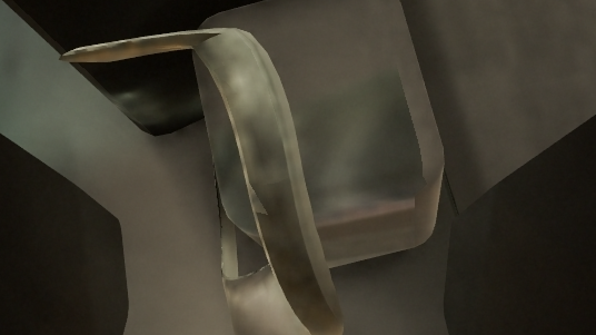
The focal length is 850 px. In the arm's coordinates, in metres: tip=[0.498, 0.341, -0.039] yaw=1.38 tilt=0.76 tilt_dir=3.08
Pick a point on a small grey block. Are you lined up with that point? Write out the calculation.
Small grey block: at (348, 74)
Where the gripper would land if it went straight down: (298, 274)
Offset right in the image ≈ 0.005 m
Offset up in the image ≈ 0.032 m
Image right, in the arm's axes = (cos(yaw), sin(yaw)) = (cos(1.38), sin(1.38)) = (0.190, 0.982)
Image up, in the arm's axes = (-sin(yaw), cos(yaw)) = (-0.982, 0.190)
Move = offset right × image right + offset up × image up = 0.005 × (0.190, 0.982) + 0.032 × (-0.982, 0.190) = (-0.030, 0.011) m
Target = tip + move = (0.498, 0.341) + (-0.030, 0.011) = (0.468, 0.352) m
Distance to move = √((-0.030)² + 0.011²) = 0.032 m
Lined up (within 0.02 m)? 0.032 ≥ 0.02, so no
